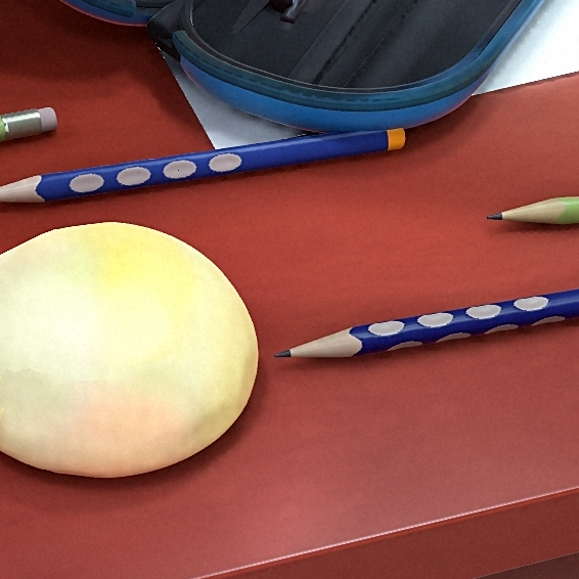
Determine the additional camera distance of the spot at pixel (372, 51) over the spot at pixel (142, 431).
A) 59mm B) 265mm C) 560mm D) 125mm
D)

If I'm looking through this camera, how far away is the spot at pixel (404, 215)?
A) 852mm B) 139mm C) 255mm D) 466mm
D)

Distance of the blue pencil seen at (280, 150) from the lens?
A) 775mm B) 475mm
B)

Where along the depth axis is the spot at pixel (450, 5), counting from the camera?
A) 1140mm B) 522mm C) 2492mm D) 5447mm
B)

